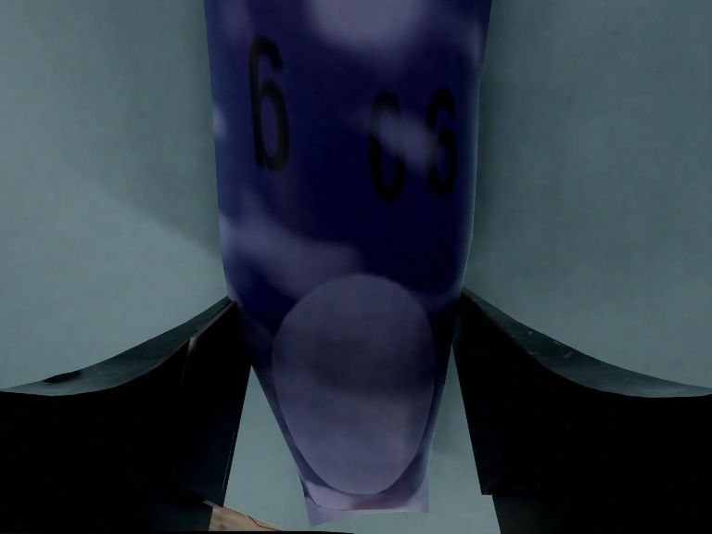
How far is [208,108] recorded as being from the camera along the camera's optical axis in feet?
0.423

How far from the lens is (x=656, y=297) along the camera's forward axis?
16.1cm

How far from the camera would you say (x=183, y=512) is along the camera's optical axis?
0.313ft

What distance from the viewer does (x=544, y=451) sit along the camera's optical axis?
0.274ft

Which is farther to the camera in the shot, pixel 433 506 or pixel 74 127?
pixel 433 506

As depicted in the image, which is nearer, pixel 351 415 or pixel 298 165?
pixel 298 165

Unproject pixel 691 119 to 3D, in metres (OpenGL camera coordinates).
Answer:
(0.105, 0.046, -0.130)

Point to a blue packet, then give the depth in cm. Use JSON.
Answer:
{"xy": [376, 192], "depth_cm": 9.4}

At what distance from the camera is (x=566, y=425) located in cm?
7.4

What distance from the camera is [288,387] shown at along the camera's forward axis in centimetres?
12.4

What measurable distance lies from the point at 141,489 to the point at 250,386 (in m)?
0.108

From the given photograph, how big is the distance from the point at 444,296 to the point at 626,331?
10.5cm

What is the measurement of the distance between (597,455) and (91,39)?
0.521 ft

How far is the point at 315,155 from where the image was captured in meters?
0.090

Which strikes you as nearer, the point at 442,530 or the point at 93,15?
the point at 93,15

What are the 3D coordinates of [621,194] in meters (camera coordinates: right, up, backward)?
(0.090, 0.025, -0.142)

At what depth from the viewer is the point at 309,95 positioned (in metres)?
0.085

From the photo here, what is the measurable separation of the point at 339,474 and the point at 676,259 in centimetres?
14.4
